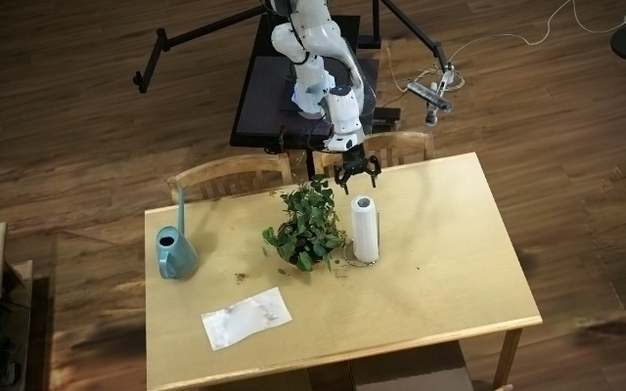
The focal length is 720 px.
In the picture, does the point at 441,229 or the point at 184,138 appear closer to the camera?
the point at 441,229

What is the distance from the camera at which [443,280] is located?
248.6cm

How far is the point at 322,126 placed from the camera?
2916 mm

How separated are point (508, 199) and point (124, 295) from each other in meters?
1.92

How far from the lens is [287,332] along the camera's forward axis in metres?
2.42

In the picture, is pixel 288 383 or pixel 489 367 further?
pixel 489 367

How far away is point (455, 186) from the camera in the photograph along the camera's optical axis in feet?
8.96

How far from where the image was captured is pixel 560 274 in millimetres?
3293

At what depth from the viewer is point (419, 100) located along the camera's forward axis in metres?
4.05

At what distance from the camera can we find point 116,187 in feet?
12.64

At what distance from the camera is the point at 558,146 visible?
12.330 ft

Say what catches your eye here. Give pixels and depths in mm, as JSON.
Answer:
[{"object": "white paper towel roll", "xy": [368, 242], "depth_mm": 2461}, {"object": "white paper sheet", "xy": [228, 325], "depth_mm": 2449}, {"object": "teal watering can", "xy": [175, 244], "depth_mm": 2478}, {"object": "dining chair", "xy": [268, 160], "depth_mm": 2764}, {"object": "potted plant", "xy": [314, 242], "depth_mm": 2436}]

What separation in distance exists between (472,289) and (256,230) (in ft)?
2.65

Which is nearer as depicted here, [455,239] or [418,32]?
[455,239]

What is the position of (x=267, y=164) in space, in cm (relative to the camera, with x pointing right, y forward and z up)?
(-17.4, 277.7, 11.8)

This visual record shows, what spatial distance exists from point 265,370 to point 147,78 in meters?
1.21

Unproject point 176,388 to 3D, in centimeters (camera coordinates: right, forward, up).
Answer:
(-43.9, 233.1, -62.2)

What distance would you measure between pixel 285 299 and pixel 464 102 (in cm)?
198.6
